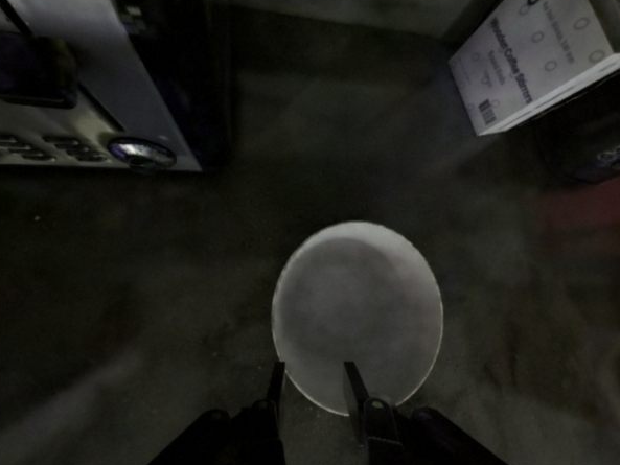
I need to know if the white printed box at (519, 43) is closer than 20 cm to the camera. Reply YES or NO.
NO.
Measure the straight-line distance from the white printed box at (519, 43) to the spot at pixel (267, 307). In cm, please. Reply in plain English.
The distance is about 47.4 cm.
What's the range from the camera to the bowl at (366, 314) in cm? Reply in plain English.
It's roughly 26.2 cm from the lens.
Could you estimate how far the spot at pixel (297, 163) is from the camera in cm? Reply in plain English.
Estimated at 27.7 cm.
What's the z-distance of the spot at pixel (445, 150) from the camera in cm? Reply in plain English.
That's 34.5 cm.
